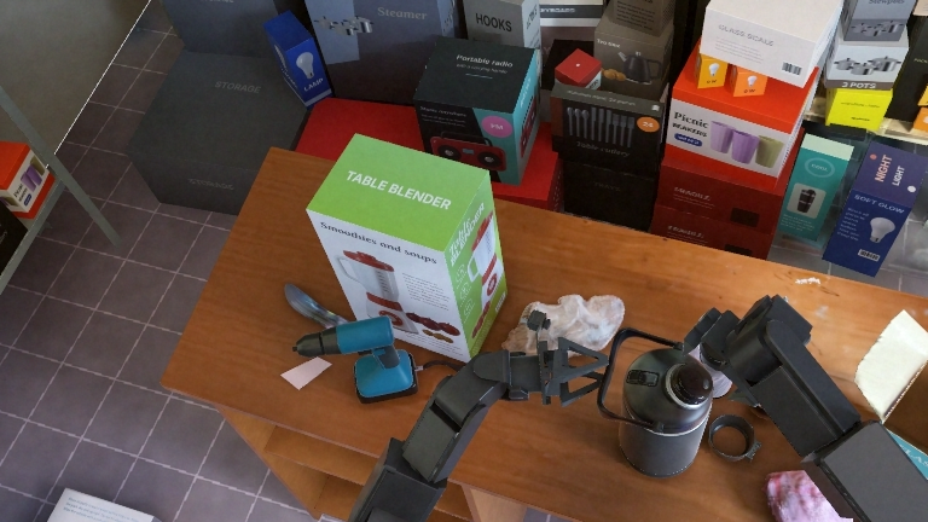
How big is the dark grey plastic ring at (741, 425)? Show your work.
Real size ~ 7.6 cm
Edges: (708, 436), (755, 439)
Apparent size = sqrt((755 - 708)**2 + (439 - 436)**2) = 47 px
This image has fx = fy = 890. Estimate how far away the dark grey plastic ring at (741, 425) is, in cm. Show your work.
Depth = focal length * real size / apparent size = 890 * 7.6 / 47 = 143.9 cm
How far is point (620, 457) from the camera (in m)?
1.513
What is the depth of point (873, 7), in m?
2.225
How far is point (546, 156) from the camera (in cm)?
274.3
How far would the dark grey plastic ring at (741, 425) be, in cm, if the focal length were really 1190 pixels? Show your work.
Depth = focal length * real size / apparent size = 1190 * 7.6 / 47 = 192.4 cm
